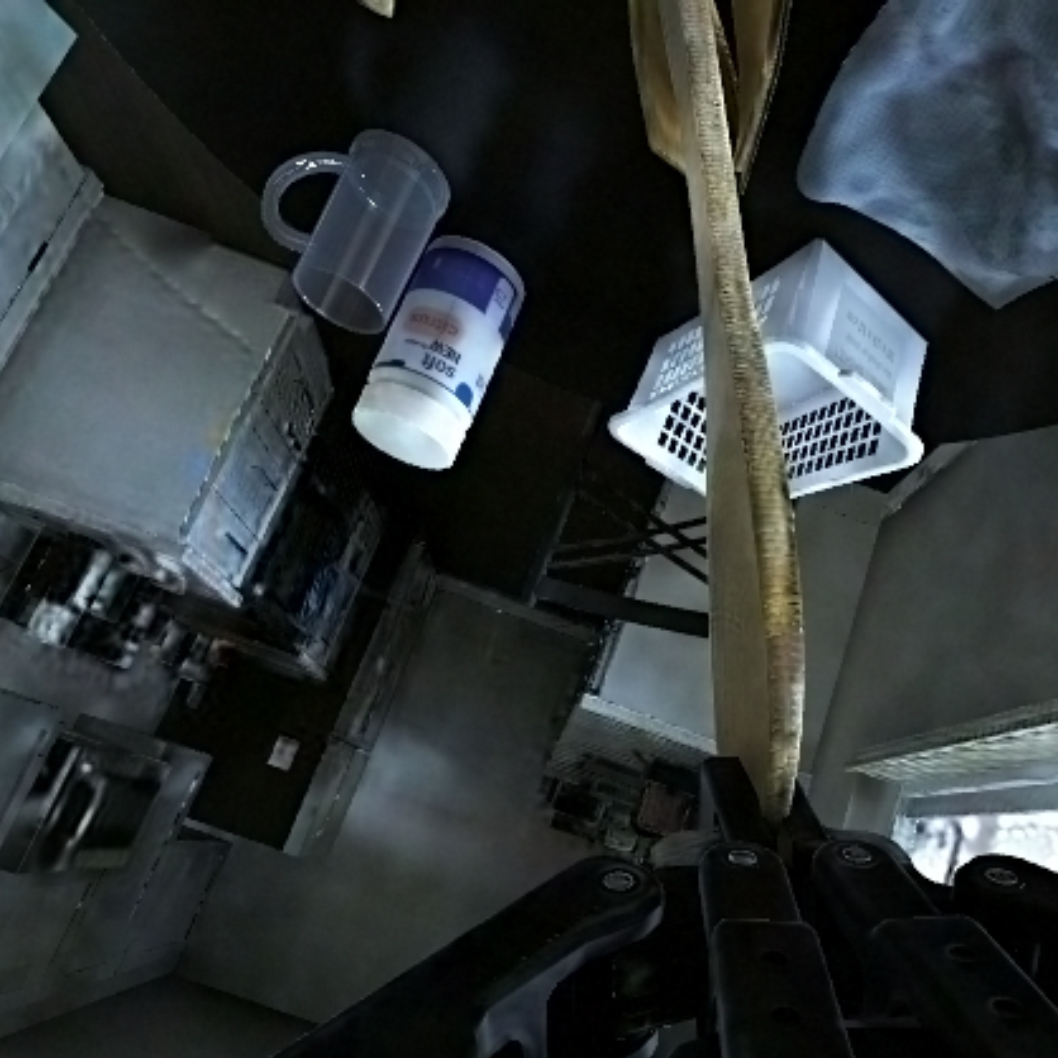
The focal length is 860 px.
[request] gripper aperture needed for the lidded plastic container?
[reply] Around 106 mm across.
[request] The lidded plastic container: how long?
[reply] Somewhere around 230 mm.
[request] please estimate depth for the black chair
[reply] Approximately 1548 mm.
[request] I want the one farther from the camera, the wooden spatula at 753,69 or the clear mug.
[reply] That's the clear mug.
